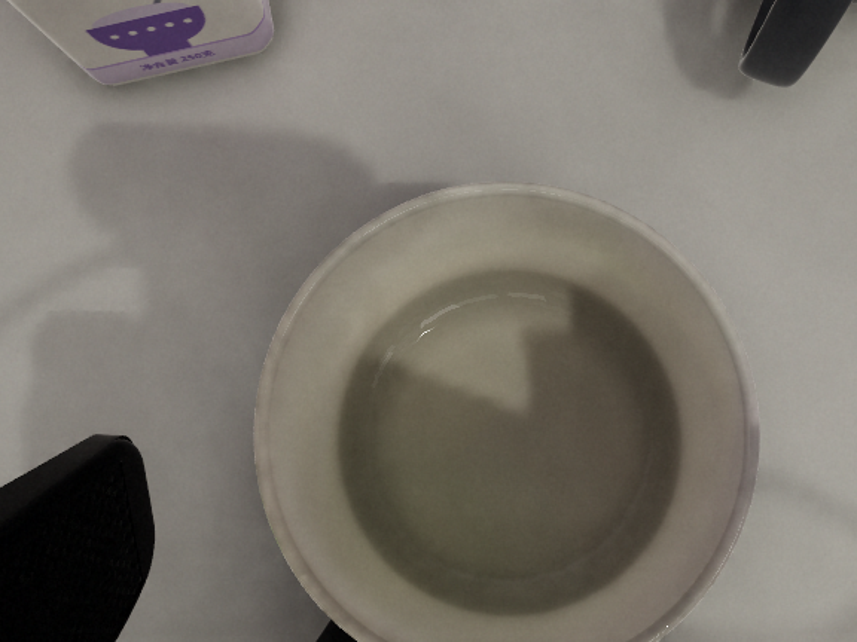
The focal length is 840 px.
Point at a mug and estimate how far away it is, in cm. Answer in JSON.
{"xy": [459, 428], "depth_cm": 22.0}
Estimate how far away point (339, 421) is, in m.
0.212
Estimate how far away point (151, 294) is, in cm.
23.5
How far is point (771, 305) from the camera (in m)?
0.228
